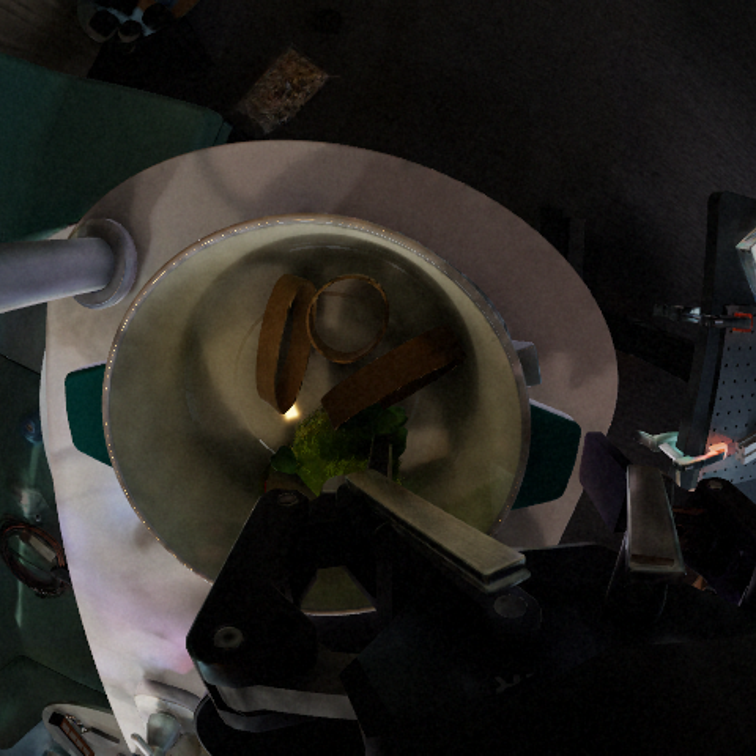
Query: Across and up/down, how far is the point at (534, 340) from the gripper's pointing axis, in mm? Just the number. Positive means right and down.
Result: [+29, -32]
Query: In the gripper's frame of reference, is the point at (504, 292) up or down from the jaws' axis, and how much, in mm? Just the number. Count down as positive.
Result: -55
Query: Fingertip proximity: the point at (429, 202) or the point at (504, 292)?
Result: point at (504, 292)
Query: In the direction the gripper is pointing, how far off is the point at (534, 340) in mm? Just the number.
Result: 43
